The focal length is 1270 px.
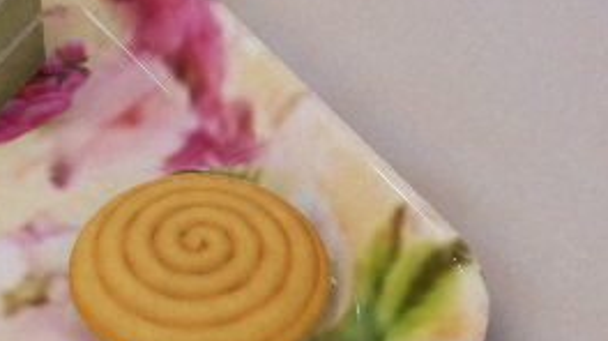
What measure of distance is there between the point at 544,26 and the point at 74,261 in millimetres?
121

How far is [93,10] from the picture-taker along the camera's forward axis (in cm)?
25.6

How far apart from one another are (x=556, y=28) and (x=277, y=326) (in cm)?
11.0

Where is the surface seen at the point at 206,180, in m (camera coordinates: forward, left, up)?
(0.212, 0.016, -0.002)

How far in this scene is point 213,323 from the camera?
19.0cm

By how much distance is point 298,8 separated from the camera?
269mm

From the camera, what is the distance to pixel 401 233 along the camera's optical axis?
203 millimetres

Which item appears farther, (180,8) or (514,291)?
(180,8)

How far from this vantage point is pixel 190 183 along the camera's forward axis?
211mm

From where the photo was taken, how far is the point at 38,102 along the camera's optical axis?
0.773 feet

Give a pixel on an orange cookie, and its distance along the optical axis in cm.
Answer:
(222, 261), 19.7 cm

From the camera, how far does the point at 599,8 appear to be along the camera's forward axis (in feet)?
0.91

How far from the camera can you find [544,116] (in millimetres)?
250

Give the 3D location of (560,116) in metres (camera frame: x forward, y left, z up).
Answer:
(0.250, -0.050, 0.010)

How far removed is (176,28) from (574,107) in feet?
0.26

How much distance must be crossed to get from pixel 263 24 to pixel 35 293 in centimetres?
8.7
